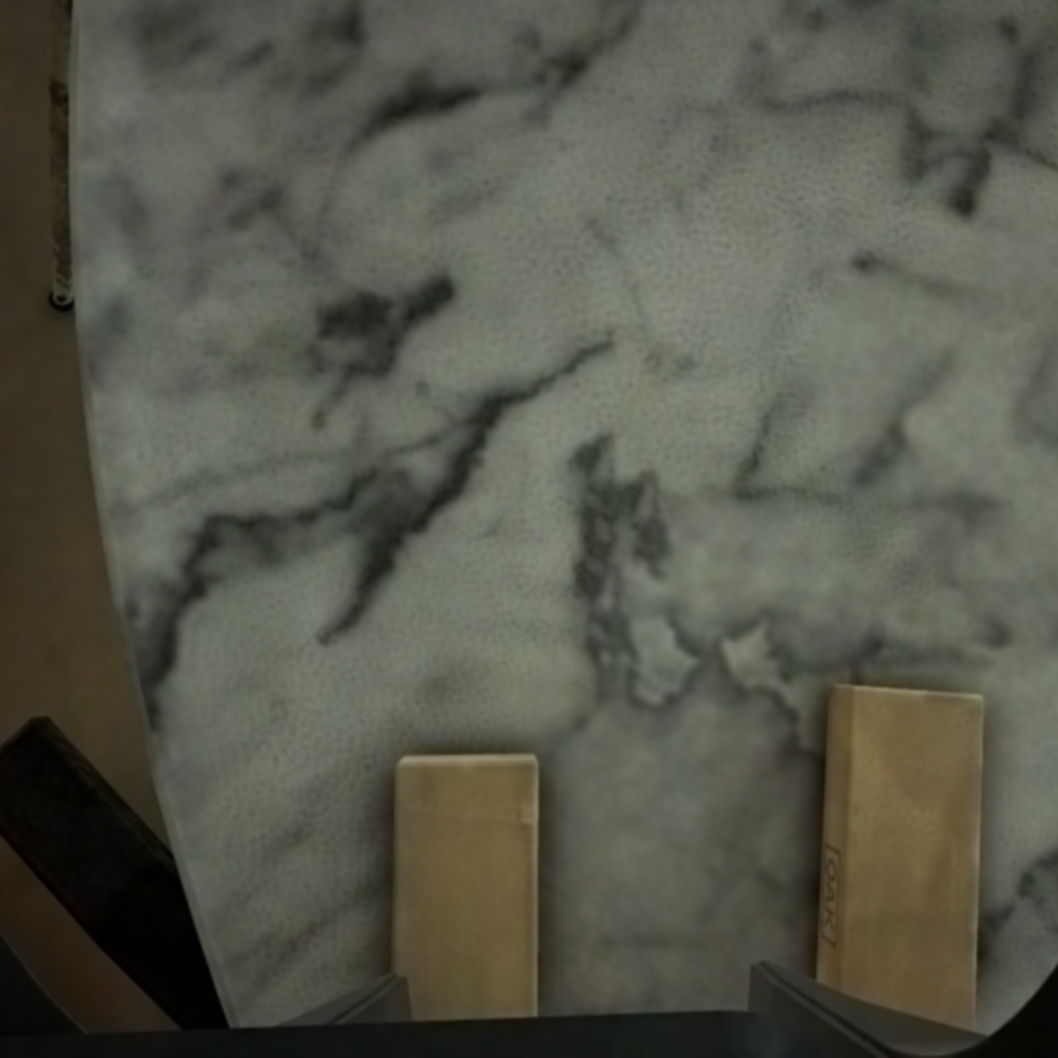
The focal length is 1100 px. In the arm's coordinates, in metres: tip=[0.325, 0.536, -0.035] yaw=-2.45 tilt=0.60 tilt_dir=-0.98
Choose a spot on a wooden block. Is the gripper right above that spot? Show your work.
Wooden block: at (889, 947)
Where the gripper would land: (562, 916)
Offset right in the picture ~ 0.057 m
Offset up in the picture ~ -0.005 m
Picture right, in the arm's axes = (cos(yaw), sin(yaw)) = (cos(-2.45), sin(-2.45)) = (-0.770, -0.638)
Picture up, in the arm's axes = (-sin(yaw), cos(yaw)) = (0.638, -0.770)
Move = offset right * picture right + offset up * picture up = 0.057 * (-0.770, -0.638) + (-0.005) * (0.638, -0.770) = (-0.047, -0.033) m
Target = tip + move = (0.325, 0.536) + (-0.047, -0.033) = (0.278, 0.503) m
Length of the move = sqrt((-0.047)**2 + (-0.033)**2) = 0.057 m
Lined up (within 0.02 m)? 0.057 >= 0.02, so no
